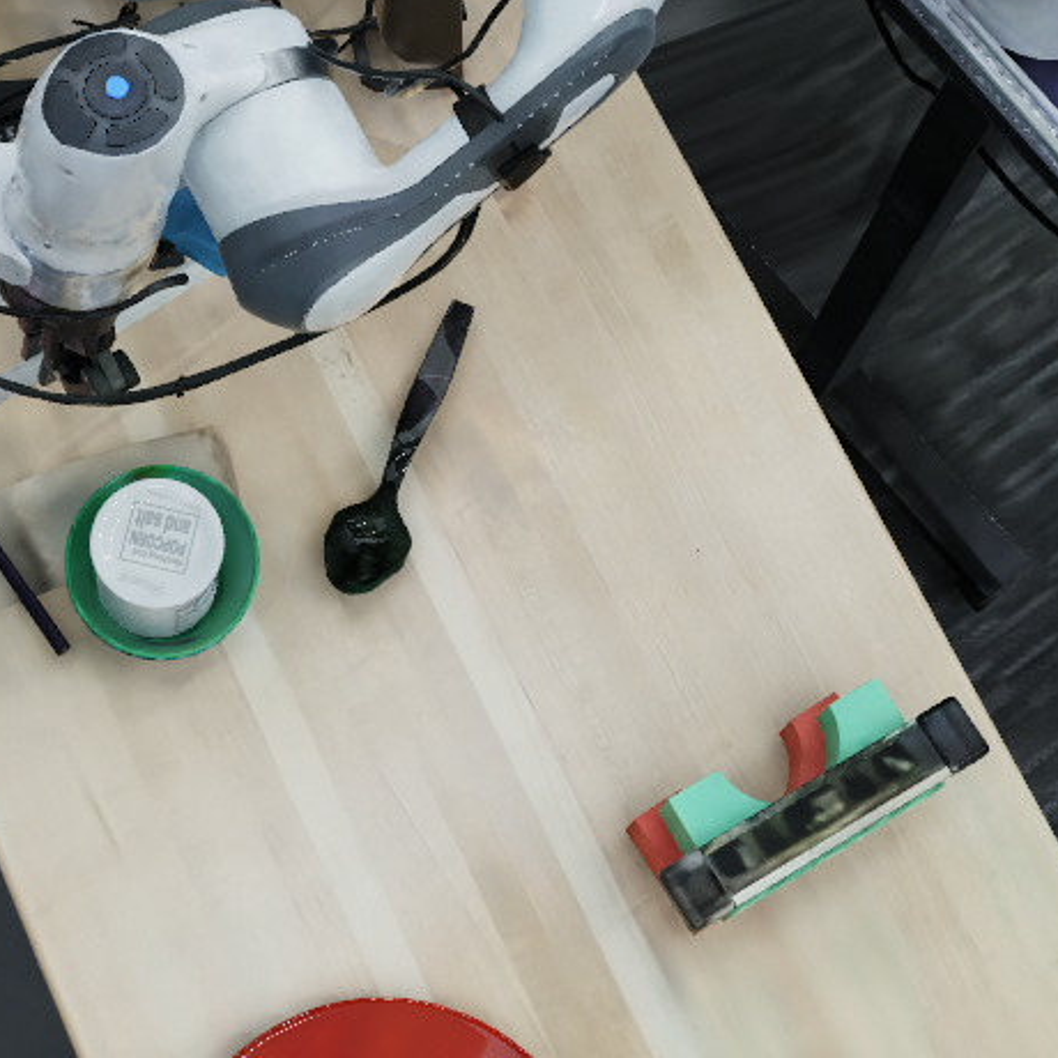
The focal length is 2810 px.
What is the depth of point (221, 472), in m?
1.787
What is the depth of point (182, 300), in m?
1.834
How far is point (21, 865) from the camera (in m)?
1.679
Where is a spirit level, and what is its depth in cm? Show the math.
Position in the image: (778, 840)
Endpoints: (671, 906), (972, 721)
Size in pixels = √((972 - 671)² + (906 - 721)²) = 353 px
True size ≈ 21.4 cm
Distance from the camera = focal length · true size / size in pixels = 2810 · 21.4 / 353 = 170.4 cm
